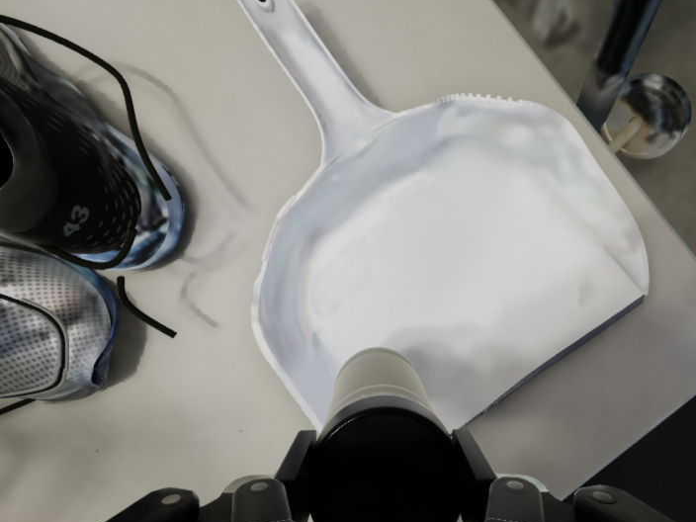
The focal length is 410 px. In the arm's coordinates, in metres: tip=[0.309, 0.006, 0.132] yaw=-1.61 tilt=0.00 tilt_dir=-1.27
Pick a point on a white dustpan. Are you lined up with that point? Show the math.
White dustpan: pixel (434, 215)
Going straight down, the gripper lands at: (382, 396)
Error right in the picture ≈ 0.039 m
Error up in the picture ≈ 0.107 m
Picture right, in the arm's axes = (cos(yaw), sin(yaw)) = (cos(-1.61), sin(-1.61)) = (-0.039, -0.999)
Picture up, in the arm's axes = (-sin(yaw), cos(yaw)) = (0.999, -0.039)
Move = error right * picture right + error up * picture up = 0.039 * (-0.039, -0.999) + 0.107 * (0.999, -0.039) = (0.105, -0.043) m
Goal = tip + move = (0.309, 0.006) + (0.105, -0.043) = (0.414, -0.037) m
Distance to move = sqrt(0.105^2 + (-0.043)^2) = 0.113 m
Lined up (within 0.02 m)? 0.113 >= 0.02, so no
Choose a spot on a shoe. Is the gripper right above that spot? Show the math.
Shoe: pixel (51, 133)
Going straight down, the gripper lands at: (382, 396)
Error right in the picture ≈ -0.175 m
Error up in the picture ≈ 0.137 m
Picture right, in the arm's axes = (cos(yaw), sin(yaw)) = (cos(-1.61), sin(-1.61)) = (-0.039, -0.999)
Picture up, in the arm's axes = (-sin(yaw), cos(yaw)) = (0.999, -0.039)
Move = error right * picture right + error up * picture up = -0.175 * (-0.039, -0.999) + 0.137 * (0.999, -0.039) = (0.144, 0.169) m
Goal = tip + move = (0.309, 0.006) + (0.144, 0.169) = (0.453, 0.175) m
Distance to move = sqrt(0.144^2 + 0.169^2) = 0.222 m
Lined up (within 0.02 m)? 0.222 >= 0.02, so no
